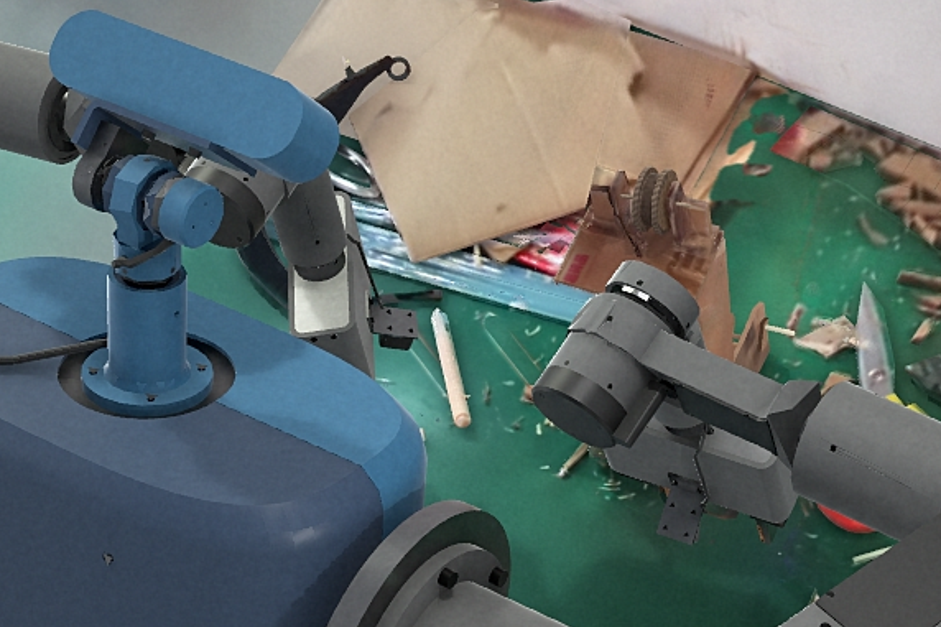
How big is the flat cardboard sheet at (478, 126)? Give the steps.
Actual size ~ 23.4 cm
Opposite edges: (368, 162), (616, 82)
Size in the image = sqrt((616 - 368)**2 + (162 - 82)**2) = 261 px
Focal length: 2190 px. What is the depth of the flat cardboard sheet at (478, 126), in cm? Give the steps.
Depth = focal length * actual size / size in the image = 2190 * 23.4 / 261 = 196.3 cm
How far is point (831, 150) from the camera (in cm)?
192.0
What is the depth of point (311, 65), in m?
2.02
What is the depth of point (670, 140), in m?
1.94
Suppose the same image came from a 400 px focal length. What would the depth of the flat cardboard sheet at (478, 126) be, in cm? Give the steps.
Depth = focal length * actual size / size in the image = 400 * 23.4 / 261 = 35.9 cm
